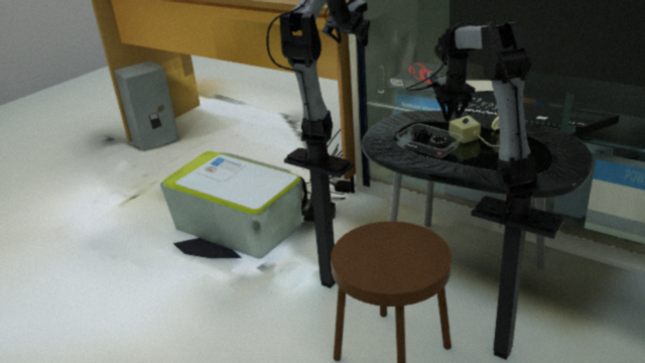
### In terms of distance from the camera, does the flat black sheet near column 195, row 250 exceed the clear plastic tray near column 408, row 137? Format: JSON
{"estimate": true}

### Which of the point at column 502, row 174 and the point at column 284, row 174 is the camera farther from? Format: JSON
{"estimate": "point at column 284, row 174"}

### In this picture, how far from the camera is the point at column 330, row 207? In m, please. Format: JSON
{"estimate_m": 1.91}

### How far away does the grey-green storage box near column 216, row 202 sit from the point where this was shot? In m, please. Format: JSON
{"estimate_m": 2.17}

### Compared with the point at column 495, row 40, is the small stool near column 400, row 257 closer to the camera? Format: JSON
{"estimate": false}

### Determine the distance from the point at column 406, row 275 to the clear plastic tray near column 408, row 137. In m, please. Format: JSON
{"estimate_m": 0.58}

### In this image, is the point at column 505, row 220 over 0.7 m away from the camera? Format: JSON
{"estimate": true}

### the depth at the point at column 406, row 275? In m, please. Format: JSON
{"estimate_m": 1.50}

